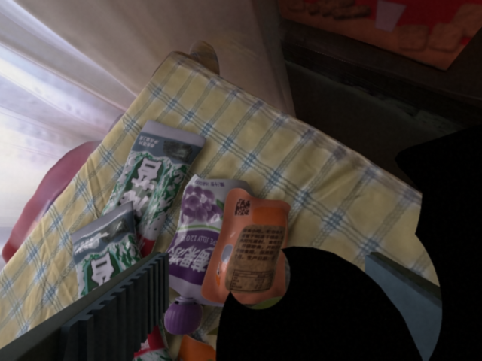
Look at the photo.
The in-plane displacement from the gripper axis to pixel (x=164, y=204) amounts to 8.9 cm to the left and 2.1 cm up.
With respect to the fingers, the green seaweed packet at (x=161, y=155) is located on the left.
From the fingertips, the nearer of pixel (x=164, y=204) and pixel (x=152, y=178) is pixel (x=164, y=204).
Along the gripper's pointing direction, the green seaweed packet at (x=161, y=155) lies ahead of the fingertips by 11.8 cm.
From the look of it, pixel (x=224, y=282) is 15.2 cm from the camera.
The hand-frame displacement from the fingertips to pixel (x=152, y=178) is 10.6 cm to the left, 4.4 cm up and 11.3 cm forward.
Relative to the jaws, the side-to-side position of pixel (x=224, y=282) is 2.7 cm to the left.
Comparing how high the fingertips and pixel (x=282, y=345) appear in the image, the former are higher.
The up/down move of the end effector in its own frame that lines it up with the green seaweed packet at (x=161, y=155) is 6.7 cm up.
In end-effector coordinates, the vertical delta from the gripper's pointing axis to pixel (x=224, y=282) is 3.1 cm down.
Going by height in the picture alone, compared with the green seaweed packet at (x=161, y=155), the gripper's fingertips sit lower.
